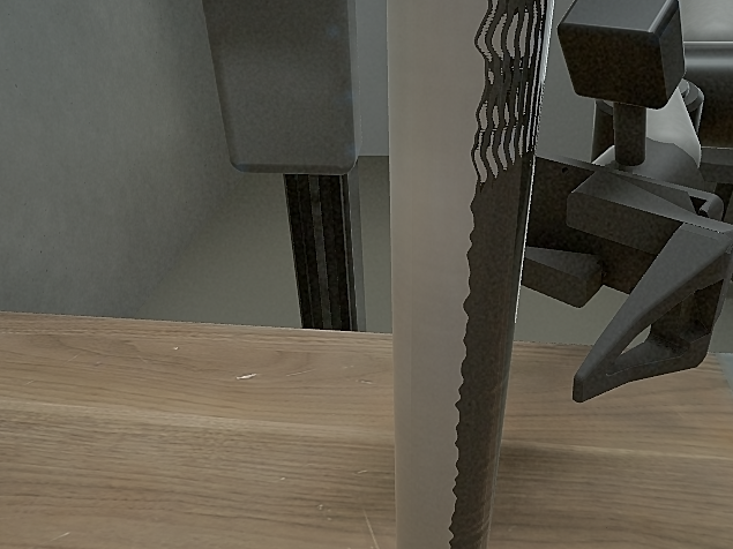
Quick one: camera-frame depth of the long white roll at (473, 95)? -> About 162 mm
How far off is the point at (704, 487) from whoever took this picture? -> About 375 mm
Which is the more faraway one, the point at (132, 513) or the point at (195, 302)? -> The point at (195, 302)
